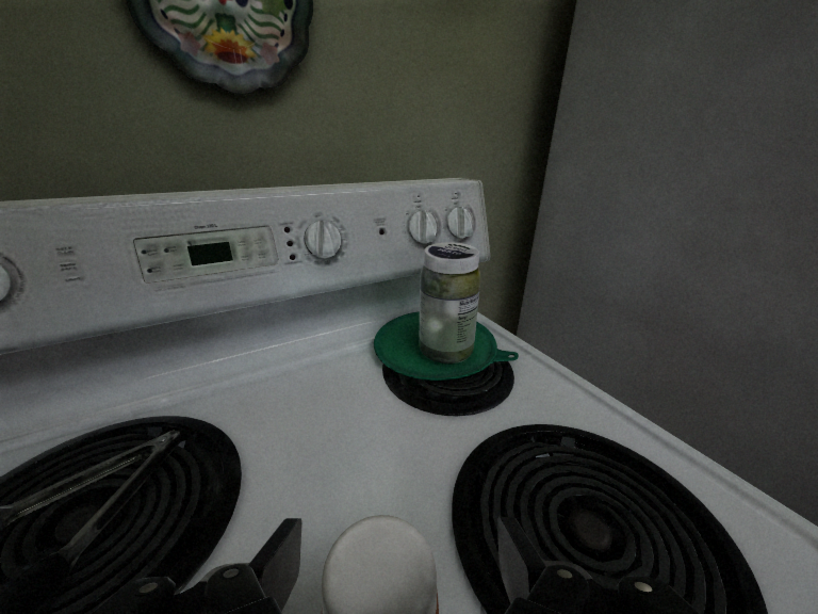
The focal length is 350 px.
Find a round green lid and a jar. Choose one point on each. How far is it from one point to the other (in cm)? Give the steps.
Round green lid: pixel (403, 349), depth ≈ 54.7 cm
Jar: pixel (438, 338), depth ≈ 48.9 cm
Gap across the image ≈ 5.4 cm
Depth gap = 54.7 - 48.9 = 5.8 cm
Straight-line distance = sqrt(gap across the image^2 + depth gap^2) = sqrt(5.4^2 + 5.8^2) = 7.9 cm
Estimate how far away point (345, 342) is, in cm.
57.4
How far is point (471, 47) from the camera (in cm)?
62.7
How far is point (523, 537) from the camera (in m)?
0.122
